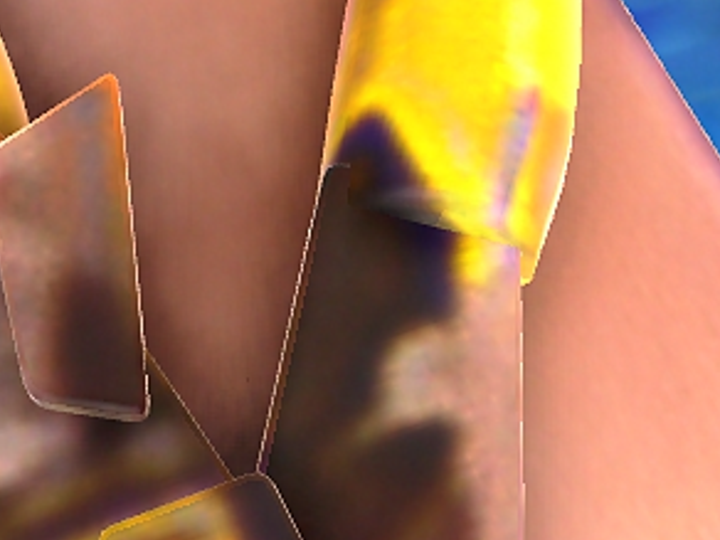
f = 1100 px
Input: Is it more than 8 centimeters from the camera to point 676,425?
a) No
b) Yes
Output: b
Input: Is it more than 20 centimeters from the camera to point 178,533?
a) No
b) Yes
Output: a
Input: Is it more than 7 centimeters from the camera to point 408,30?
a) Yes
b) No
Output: a
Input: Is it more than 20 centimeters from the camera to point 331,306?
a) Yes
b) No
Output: b
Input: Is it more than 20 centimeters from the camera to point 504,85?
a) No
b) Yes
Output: a
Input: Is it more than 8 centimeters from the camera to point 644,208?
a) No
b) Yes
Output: b
